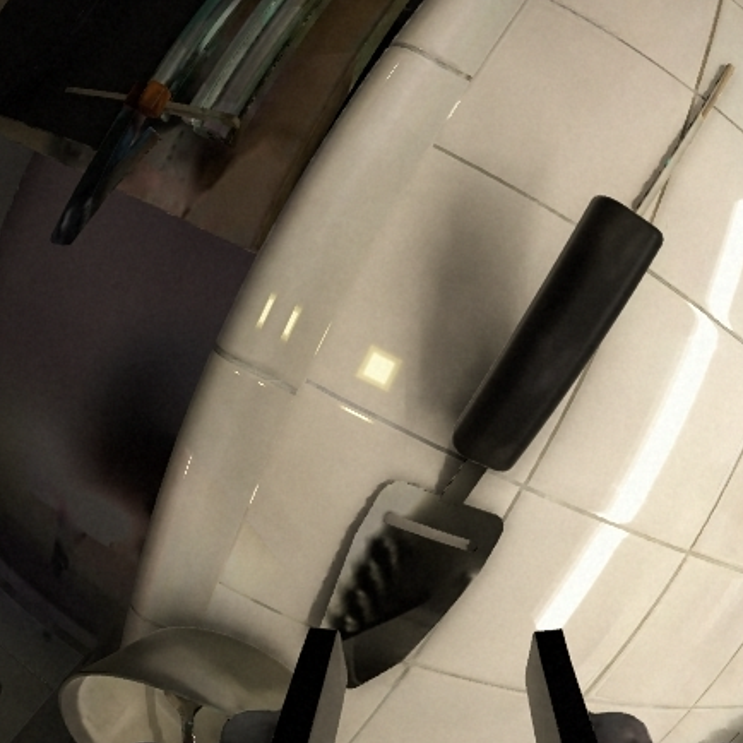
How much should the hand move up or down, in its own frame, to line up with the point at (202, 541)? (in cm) 2.8 cm down
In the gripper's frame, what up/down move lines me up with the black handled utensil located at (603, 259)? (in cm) 9.5 cm up
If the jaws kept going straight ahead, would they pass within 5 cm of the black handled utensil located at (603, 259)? no
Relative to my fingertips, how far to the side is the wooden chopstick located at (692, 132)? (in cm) 12.9 cm right
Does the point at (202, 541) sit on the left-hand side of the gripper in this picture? yes
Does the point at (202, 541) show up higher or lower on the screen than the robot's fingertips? higher
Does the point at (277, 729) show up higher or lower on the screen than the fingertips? lower
